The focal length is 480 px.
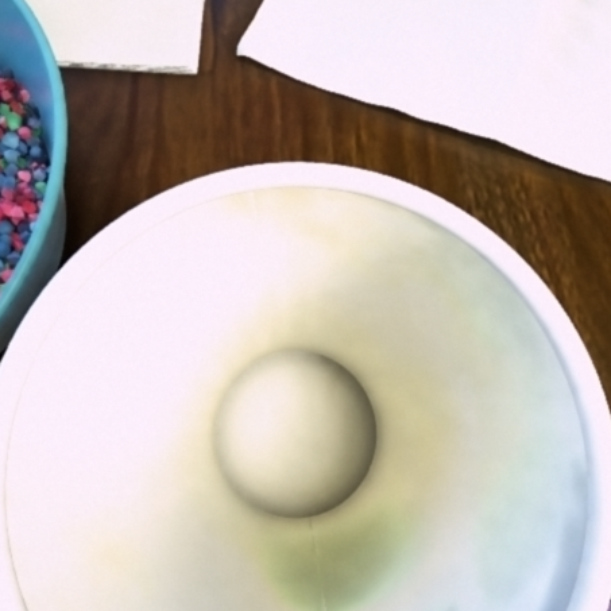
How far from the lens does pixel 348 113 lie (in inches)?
8.23

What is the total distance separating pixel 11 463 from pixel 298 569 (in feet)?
0.27

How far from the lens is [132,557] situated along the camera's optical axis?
90mm

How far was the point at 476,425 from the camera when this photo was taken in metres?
0.10

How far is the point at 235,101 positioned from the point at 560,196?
144mm

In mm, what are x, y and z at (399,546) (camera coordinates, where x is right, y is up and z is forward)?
(22, -56, 114)

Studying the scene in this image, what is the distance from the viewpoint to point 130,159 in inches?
7.92

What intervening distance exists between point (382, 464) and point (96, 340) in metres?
0.11

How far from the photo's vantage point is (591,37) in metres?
0.21

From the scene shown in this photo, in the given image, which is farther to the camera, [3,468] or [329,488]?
[329,488]

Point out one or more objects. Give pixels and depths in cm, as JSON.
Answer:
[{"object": "white paper towel", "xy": [497, 11], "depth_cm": 20.9}]

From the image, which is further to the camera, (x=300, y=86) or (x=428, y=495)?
(x=300, y=86)

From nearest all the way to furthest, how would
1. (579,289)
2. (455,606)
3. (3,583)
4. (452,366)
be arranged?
(3,583) < (455,606) < (452,366) < (579,289)

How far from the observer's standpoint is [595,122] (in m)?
0.20

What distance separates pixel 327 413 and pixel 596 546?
4.46 inches

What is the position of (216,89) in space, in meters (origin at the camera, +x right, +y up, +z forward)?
(-0.040, 0.095, 0.210)

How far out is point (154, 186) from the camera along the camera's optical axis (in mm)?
199

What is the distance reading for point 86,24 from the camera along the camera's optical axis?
0.21 m
